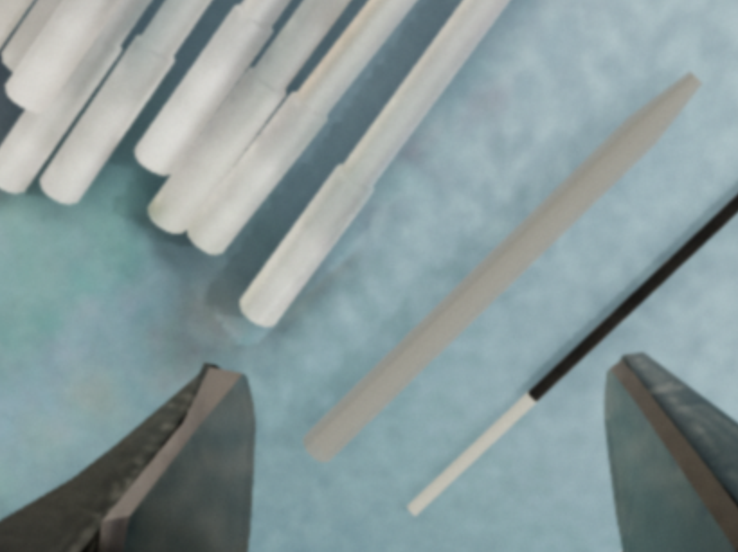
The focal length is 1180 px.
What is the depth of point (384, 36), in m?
0.260
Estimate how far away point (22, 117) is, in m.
0.264
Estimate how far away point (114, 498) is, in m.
0.098
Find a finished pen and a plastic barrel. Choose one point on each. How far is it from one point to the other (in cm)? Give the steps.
Finished pen: pixel (301, 254), depth ≈ 27.0 cm
Plastic barrel: pixel (533, 229), depth ≈ 27.1 cm
Offset in the image plane ≈ 5.4 cm
Depth offset = 27.1 - 27.0 = 0.1 cm
Total distance = √(offset in the image plane² + depth offset²) = √(5.4² + 0.1²) = 5.4 cm
